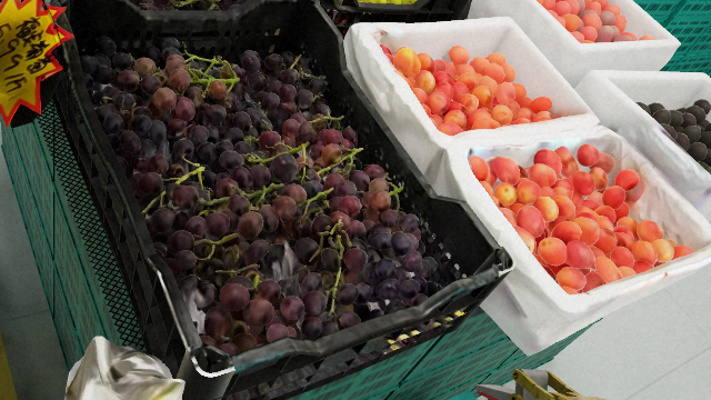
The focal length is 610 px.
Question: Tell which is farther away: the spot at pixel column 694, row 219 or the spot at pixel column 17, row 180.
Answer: the spot at pixel column 17, row 180

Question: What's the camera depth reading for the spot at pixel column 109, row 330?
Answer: roughly 86.5 cm

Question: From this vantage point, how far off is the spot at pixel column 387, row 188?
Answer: roughly 79.5 cm

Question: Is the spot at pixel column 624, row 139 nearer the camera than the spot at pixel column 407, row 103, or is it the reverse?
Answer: the spot at pixel column 407, row 103

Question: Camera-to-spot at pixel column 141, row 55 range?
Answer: roughly 86.3 cm

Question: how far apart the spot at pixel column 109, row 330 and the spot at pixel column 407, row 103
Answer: roughly 53.4 cm

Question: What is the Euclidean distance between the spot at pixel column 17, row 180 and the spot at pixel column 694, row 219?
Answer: roughly 142.6 cm

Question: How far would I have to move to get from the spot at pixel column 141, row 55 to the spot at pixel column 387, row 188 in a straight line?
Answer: roughly 39.6 cm

